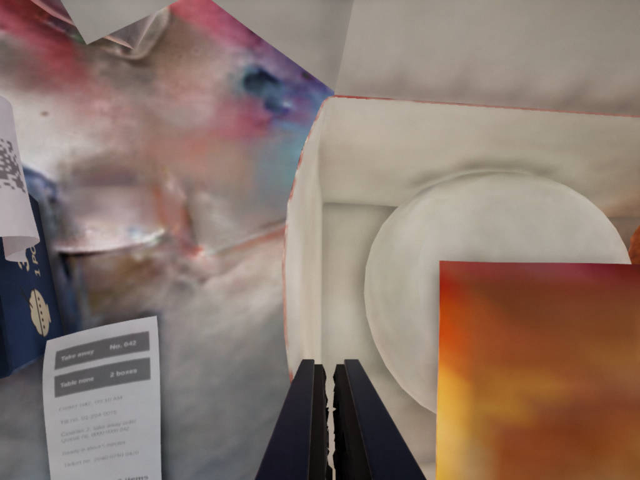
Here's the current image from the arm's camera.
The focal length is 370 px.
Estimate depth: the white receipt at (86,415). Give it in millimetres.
208 millimetres.
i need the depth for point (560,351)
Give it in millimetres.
100 millimetres.
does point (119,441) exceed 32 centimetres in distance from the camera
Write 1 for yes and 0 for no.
0
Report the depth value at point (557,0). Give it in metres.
0.07 metres.
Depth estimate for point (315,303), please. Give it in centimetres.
13 centimetres.
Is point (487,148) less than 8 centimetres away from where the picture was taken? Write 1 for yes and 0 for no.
0
